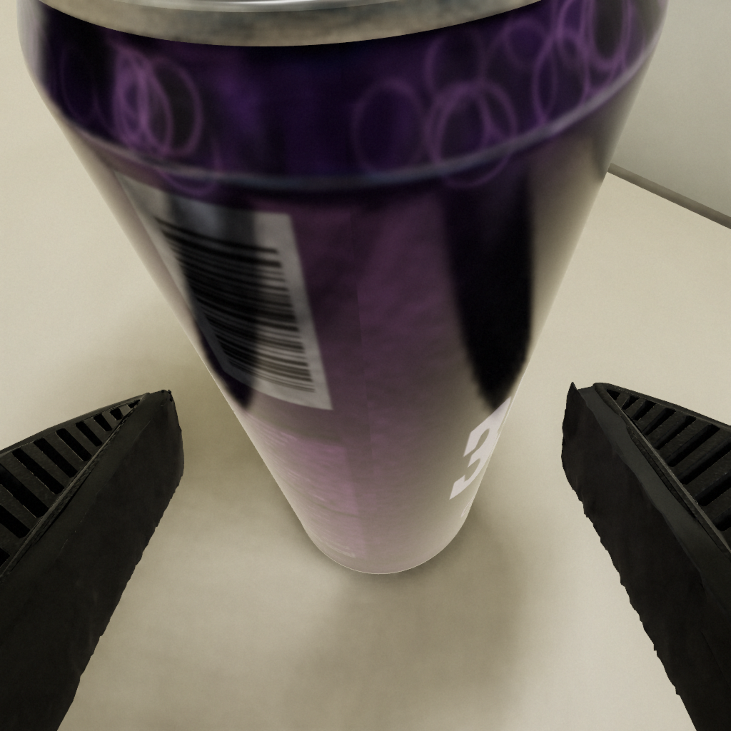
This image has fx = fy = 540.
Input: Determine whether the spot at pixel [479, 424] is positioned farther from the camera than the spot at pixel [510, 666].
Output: nope
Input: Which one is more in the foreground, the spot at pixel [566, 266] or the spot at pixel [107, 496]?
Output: The spot at pixel [566, 266], by the look of it.
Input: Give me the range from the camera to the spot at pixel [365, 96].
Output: It's about 3.2 cm away.
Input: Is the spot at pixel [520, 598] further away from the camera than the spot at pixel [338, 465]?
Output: yep
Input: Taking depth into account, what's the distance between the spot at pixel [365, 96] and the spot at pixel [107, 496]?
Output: ~8.7 cm
